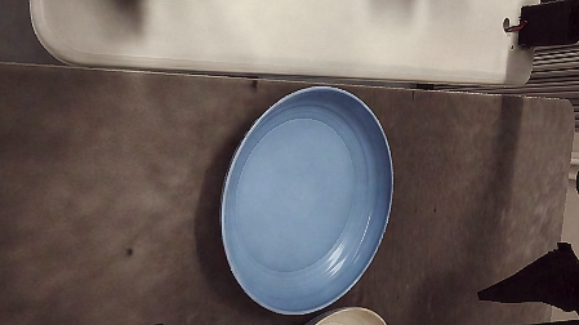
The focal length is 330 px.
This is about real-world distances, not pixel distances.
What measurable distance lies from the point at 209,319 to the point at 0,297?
0.154 meters

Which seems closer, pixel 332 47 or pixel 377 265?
pixel 332 47

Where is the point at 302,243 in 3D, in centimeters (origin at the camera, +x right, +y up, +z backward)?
(0.8, -7.6, -32.8)

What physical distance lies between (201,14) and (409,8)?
24.9 cm

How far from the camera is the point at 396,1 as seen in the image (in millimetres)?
371

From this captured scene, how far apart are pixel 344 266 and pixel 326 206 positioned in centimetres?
6.3

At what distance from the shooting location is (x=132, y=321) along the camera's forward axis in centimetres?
23.0

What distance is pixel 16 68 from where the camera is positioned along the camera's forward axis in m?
0.165

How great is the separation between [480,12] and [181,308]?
1.644 ft

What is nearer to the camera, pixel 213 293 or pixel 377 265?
pixel 213 293

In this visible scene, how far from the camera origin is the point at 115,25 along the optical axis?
19.3 cm

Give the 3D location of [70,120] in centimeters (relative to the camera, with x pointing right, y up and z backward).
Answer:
(-13.9, 2.6, -18.7)

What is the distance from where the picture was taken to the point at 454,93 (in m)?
0.477

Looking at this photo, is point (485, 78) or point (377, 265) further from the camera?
point (485, 78)

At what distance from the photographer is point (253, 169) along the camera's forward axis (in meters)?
0.280

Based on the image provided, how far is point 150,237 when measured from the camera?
232 millimetres

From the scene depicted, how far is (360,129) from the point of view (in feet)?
1.134

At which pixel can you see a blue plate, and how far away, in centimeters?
(275, 209), 30.1 centimeters
